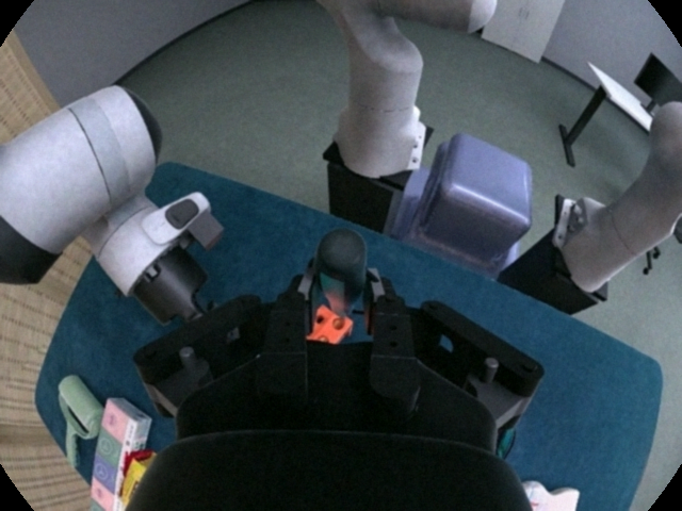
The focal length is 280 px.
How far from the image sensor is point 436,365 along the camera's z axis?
0.329 feet

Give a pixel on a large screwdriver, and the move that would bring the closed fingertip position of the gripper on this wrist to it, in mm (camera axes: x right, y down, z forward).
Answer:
(342, 276), offset (0, -9, -32)

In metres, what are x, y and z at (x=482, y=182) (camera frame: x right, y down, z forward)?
(0.268, -0.139, 0.463)

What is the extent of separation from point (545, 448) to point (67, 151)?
0.660m

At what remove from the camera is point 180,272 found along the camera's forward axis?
224mm

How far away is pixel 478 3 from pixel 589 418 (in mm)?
658

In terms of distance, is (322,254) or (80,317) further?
(80,317)

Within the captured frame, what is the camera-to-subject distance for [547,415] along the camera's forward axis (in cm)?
30.9

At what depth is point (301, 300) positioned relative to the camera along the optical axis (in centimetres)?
11.2

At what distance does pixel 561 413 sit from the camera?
1.006 ft

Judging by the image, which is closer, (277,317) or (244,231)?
(277,317)

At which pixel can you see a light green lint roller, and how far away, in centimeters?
(74, 389), 27.1 centimeters

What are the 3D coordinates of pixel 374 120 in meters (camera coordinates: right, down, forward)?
(0.052, -0.209, 0.390)

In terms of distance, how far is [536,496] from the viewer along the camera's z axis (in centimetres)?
22.6

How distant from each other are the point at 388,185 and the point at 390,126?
12.3 cm

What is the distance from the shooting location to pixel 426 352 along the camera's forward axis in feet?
0.357

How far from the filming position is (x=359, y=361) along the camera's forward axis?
0.077m

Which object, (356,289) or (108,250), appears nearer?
(356,289)

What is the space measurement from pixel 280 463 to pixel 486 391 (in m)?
0.073
